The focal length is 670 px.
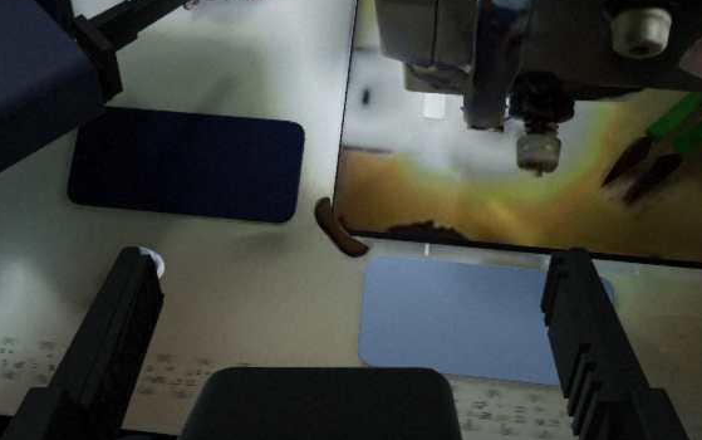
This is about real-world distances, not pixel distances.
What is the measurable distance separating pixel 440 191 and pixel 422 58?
6.43 inches

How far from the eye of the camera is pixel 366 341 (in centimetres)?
40.6

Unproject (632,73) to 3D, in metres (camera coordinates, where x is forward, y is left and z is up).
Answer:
(0.258, -0.111, 0.058)

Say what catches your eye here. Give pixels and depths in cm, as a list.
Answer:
- knob [536,157]: 27.7 cm

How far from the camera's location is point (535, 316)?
399mm

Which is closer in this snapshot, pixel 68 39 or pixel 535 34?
pixel 535 34

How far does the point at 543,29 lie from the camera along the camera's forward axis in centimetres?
23.3

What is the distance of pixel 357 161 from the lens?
16.90 inches

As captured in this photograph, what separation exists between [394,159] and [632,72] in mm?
190

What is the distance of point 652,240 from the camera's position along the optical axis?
40.3cm

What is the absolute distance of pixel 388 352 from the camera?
1.325 feet

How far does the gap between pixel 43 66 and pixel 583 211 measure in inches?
12.19

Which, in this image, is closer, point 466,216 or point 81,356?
point 81,356

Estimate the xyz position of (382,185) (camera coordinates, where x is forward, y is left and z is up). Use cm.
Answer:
(42.5, -2.0, 2.2)

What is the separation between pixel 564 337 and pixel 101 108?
0.29 meters

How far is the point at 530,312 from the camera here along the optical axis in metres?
0.40

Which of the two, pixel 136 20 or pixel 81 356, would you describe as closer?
pixel 81 356

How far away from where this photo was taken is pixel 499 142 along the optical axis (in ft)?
1.39
